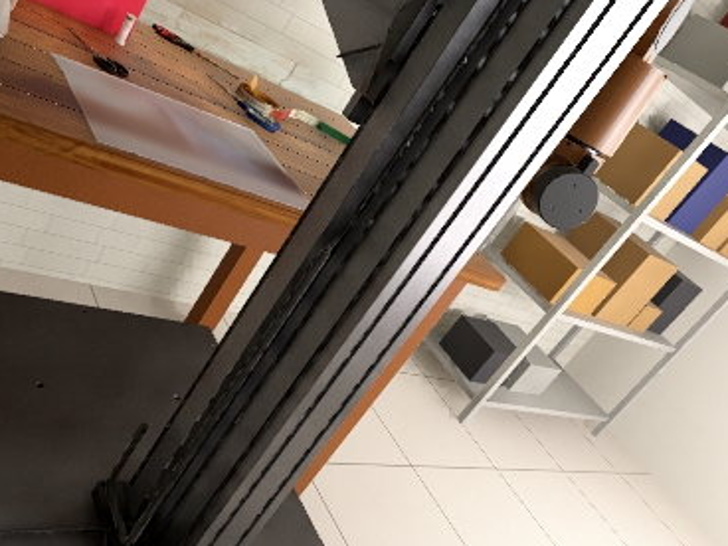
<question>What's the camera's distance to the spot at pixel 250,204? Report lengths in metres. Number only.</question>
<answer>1.06</answer>
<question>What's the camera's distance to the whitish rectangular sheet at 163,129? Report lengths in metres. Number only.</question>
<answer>1.06</answer>
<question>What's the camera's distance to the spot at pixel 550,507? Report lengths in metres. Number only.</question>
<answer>2.58</answer>
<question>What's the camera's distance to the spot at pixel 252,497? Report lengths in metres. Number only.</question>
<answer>0.81</answer>
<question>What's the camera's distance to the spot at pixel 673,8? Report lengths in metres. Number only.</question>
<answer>1.12</answer>
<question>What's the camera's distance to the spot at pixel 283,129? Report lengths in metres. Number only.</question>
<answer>1.48</answer>
